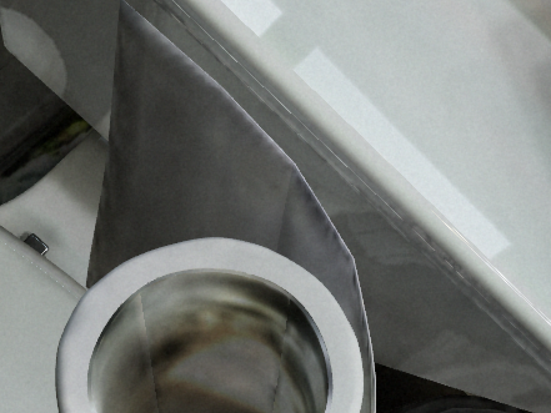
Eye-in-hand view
So how far away from us is the toilet paper roll near column 209, row 368 in this picture?
~163 millimeters.
How far do you reckon the surface at column 482, row 21 is from the toilet paper roll near column 209, row 368?
~159 millimeters.
How far off is the surface at column 199, row 74 from whoever took this picture?
~178 millimeters.
What's the range from the camera to the surface at column 547, row 270?
~249 millimeters.
How far is the surface at column 95, row 371 from me, looking through this camera?
~120 millimeters.
What distance is the surface at column 229, row 147 from the camera at?
~179 millimeters.
Between the surface at column 248, row 213 and the surface at column 482, row 21, which is at greater depth?
The surface at column 482, row 21.
At what distance from the camera does the surface at column 512, row 277 appear?
~245 millimeters.
